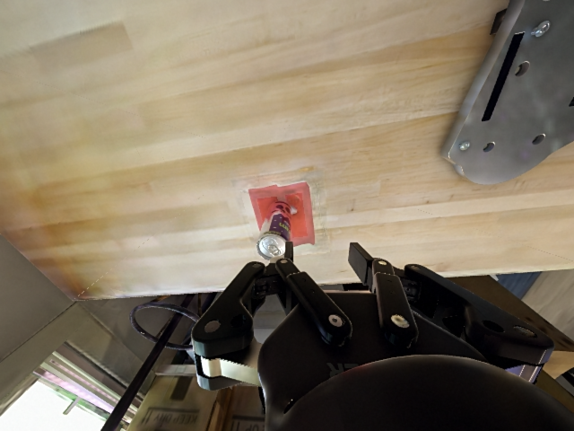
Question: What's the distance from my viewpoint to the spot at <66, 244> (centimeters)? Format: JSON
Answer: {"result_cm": 47.2}

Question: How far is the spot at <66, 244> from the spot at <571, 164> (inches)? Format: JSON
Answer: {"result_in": 45.5}

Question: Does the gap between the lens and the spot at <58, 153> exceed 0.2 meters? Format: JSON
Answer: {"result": true}

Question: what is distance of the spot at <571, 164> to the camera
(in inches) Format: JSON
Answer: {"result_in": 12.0}

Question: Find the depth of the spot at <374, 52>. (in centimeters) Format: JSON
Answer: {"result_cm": 25.3}

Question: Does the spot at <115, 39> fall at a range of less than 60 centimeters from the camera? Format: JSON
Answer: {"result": true}

